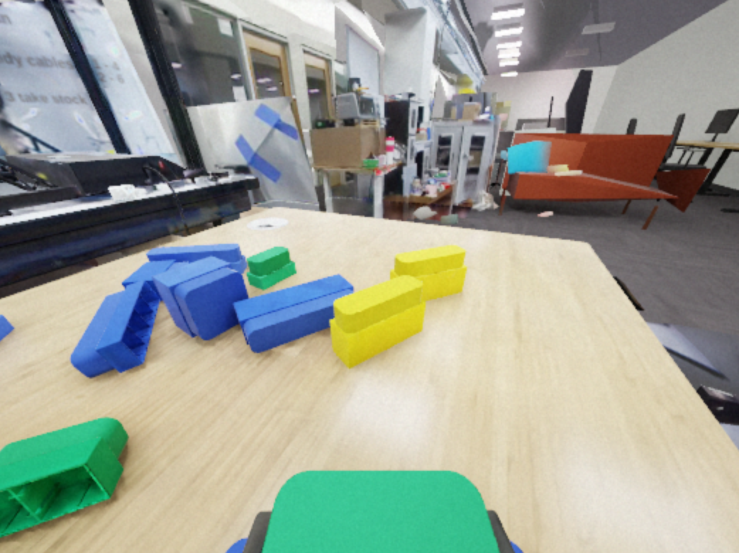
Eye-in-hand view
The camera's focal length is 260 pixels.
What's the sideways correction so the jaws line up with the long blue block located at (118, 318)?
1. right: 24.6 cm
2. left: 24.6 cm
2
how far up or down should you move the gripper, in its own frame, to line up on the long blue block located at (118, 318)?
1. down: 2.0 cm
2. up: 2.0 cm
2
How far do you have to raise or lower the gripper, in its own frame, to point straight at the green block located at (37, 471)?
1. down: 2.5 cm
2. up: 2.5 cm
1
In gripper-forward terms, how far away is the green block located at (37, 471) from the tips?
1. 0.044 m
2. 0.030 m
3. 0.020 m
1
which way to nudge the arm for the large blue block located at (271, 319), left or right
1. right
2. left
2
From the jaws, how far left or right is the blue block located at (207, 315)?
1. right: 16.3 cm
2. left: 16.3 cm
2
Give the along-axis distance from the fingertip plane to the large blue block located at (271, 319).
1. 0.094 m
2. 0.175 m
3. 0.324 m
2
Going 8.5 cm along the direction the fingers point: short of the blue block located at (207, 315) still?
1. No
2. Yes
2
